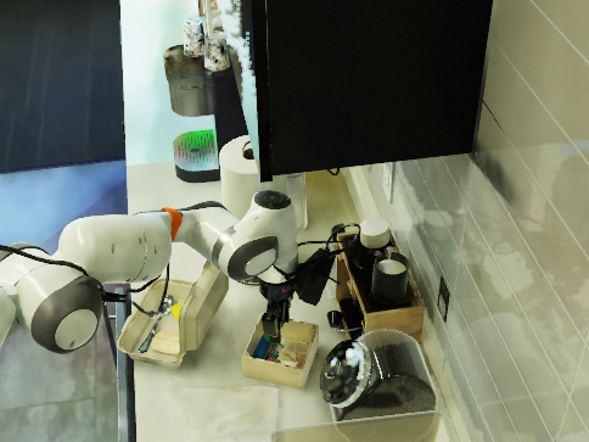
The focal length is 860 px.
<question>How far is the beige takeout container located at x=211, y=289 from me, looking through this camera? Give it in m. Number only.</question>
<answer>1.75</answer>
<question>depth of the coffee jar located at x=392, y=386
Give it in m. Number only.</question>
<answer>1.55</answer>
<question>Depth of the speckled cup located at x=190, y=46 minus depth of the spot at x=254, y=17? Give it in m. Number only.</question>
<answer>1.05</answer>
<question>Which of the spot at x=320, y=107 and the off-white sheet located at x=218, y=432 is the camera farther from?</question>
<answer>off-white sheet located at x=218, y=432</answer>
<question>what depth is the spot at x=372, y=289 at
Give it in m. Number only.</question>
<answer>1.69</answer>
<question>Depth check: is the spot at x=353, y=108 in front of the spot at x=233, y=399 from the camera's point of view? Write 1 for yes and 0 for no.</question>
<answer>1</answer>
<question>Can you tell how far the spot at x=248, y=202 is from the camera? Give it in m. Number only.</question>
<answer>1.87</answer>
